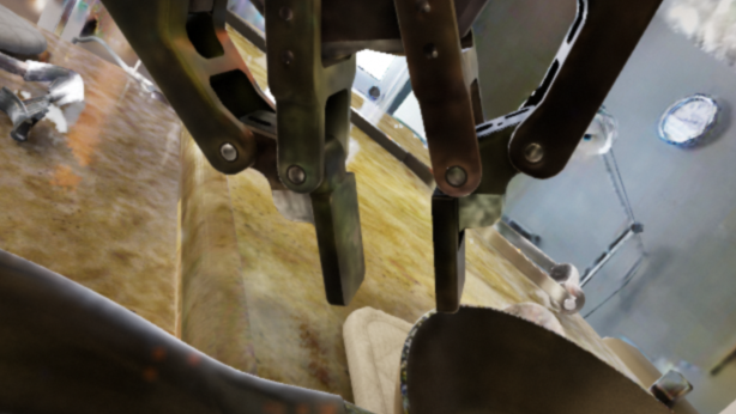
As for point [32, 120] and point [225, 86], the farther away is point [32, 120].
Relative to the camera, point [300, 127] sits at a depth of 0.128 m.
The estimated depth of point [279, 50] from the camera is 0.118 m.
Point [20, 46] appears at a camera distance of 0.655 m.
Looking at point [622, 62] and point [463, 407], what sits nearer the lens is point [622, 62].
